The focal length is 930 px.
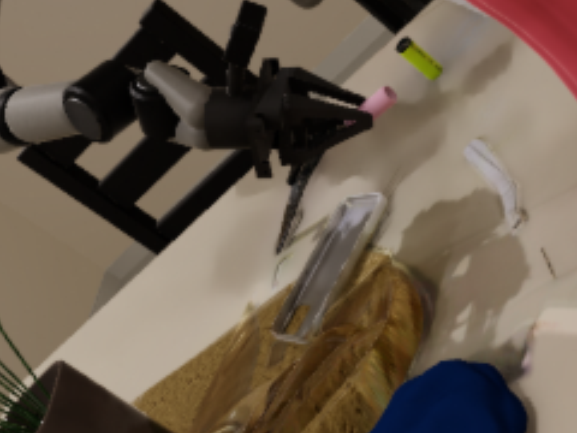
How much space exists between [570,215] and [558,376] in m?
0.121

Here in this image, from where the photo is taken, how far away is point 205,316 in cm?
100.8

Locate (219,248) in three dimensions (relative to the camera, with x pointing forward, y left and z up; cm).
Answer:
(109.5, 8.0, -3.8)

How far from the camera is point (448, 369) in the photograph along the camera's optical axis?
1.873ft

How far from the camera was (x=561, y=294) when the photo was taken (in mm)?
567

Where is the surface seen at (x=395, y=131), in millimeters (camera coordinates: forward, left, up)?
(895, -103, 82)

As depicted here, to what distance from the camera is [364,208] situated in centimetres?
84.3

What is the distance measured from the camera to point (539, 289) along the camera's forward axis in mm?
586

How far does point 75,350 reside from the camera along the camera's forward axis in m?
1.328

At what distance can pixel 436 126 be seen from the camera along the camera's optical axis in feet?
2.727

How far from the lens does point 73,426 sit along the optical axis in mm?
733

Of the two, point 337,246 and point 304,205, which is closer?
point 337,246

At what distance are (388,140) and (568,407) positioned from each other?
0.427 m

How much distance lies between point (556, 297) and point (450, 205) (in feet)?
0.576

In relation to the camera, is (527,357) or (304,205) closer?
(527,357)

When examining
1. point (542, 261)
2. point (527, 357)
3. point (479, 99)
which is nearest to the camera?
point (527, 357)

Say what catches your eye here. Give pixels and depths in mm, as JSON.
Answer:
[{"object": "black handled scissors", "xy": [299, 174], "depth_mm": 1005}, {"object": "grey phone case", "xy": [349, 232], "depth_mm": 839}, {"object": "narrow white strip", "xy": [474, 152], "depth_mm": 744}]

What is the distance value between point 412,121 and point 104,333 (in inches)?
23.07
